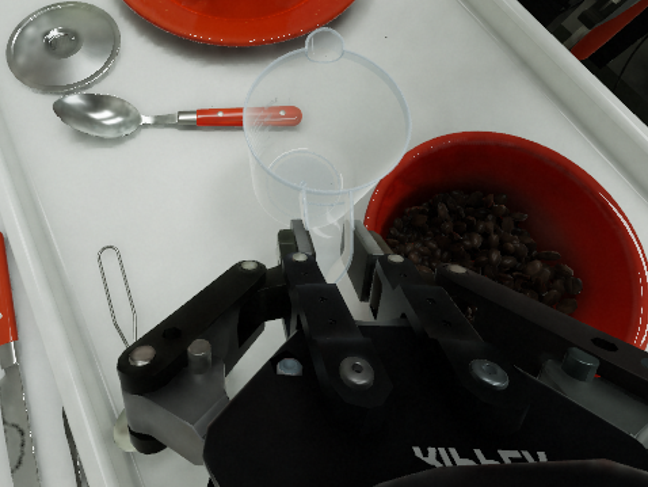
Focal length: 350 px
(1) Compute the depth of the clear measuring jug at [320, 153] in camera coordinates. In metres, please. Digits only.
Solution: 0.258
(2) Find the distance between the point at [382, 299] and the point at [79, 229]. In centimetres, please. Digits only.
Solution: 22.5
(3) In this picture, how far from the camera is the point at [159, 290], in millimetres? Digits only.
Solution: 228
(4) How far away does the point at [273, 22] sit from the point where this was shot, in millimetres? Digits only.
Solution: 281
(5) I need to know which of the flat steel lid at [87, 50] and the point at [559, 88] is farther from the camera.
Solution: point at [559, 88]
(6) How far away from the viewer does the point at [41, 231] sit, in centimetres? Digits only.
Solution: 21.0
